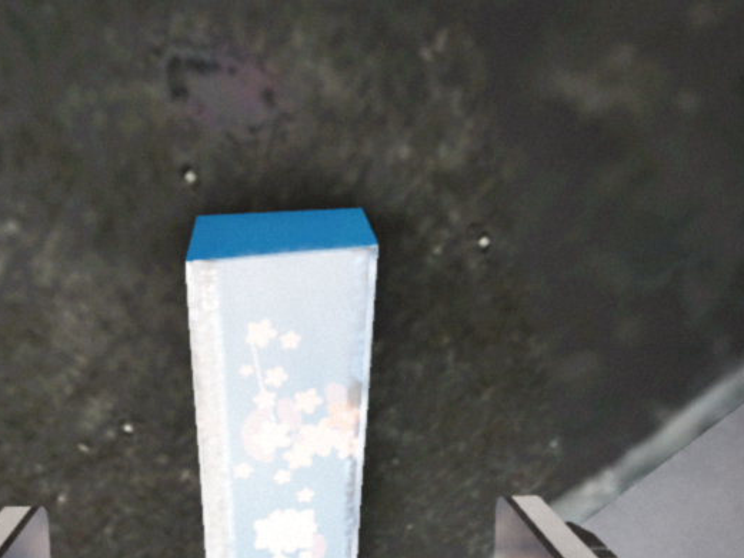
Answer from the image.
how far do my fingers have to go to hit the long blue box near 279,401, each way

0.3 cm to the right, 1.0 cm up, 6.5 cm forward

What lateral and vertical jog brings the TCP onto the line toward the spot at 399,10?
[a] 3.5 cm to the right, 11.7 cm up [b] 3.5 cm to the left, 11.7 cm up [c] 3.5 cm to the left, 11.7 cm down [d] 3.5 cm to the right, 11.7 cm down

[a]

